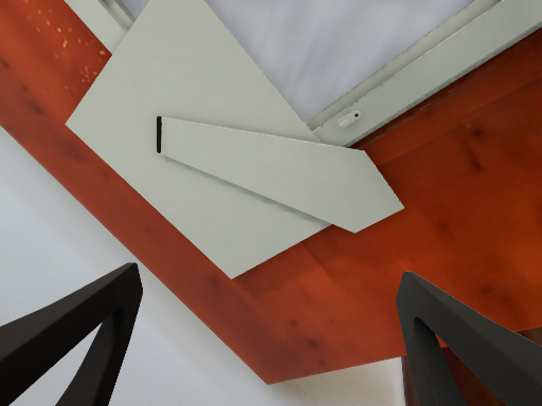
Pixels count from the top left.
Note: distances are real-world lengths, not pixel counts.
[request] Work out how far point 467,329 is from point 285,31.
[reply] 10.2 inches
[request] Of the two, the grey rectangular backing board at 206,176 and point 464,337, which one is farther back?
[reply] the grey rectangular backing board at 206,176
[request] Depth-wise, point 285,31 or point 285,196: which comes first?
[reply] point 285,31
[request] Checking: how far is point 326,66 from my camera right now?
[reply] 11.0 inches
